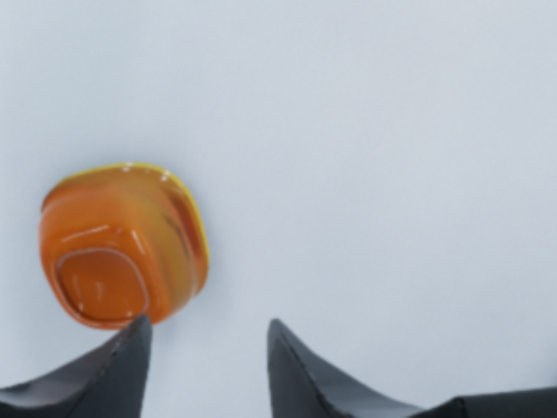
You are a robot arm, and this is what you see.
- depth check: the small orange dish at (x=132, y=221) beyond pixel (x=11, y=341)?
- no
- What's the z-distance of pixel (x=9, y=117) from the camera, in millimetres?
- 204 mm
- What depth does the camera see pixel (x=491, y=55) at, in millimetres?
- 197 mm
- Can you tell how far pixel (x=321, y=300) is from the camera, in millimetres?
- 266 mm
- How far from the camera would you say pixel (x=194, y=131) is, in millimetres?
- 215 mm
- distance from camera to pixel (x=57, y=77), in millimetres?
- 197 mm
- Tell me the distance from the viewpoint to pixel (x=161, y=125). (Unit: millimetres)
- 213 mm
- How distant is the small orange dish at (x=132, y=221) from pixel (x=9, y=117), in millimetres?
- 100 mm
